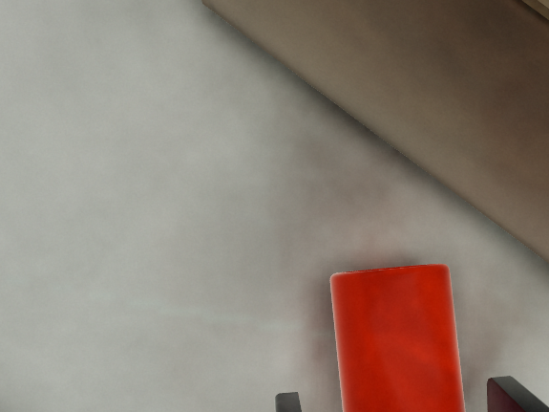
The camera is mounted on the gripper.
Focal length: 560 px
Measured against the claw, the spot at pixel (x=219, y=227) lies left.
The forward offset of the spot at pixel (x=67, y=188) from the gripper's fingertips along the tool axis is forty millimetres.
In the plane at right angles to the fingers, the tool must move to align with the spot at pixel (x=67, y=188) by one hundred four millimetres to the left and sixty-three millimetres up.
